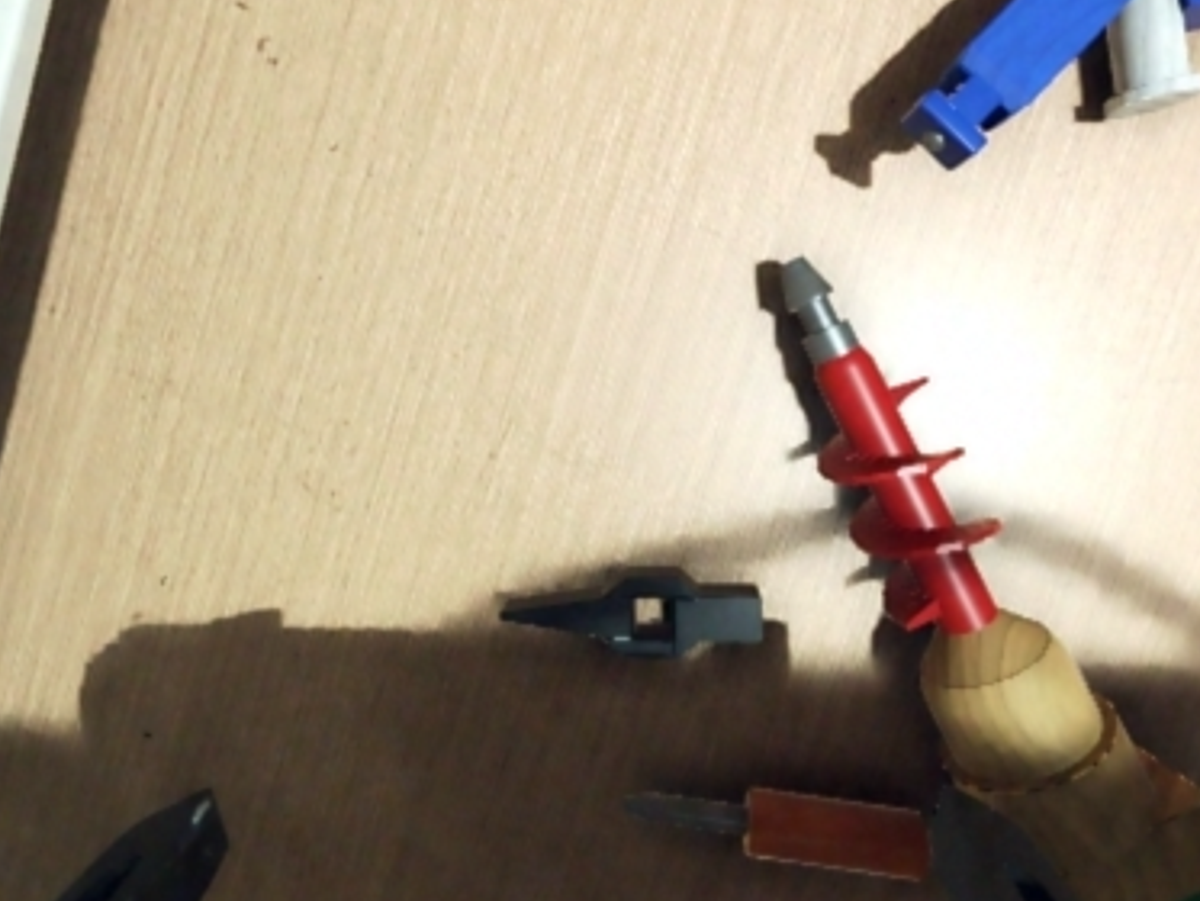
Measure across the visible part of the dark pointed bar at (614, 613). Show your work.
Real span ≈ 5.1 cm
Edge pixels: (498, 613), (761, 613)
Span in pixels = 761 - 498 = 263 px
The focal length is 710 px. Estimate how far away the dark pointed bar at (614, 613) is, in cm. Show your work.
Depth = focal length × real span / span in pixels = 710 × 5.1 / 263 = 13.8 cm
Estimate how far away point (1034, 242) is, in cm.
13.9
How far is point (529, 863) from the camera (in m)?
0.148
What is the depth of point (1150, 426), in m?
0.139
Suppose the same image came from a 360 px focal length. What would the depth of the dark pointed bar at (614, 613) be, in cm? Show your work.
Depth = focal length × real span / span in pixels = 360 × 5.1 / 263 = 7.0 cm
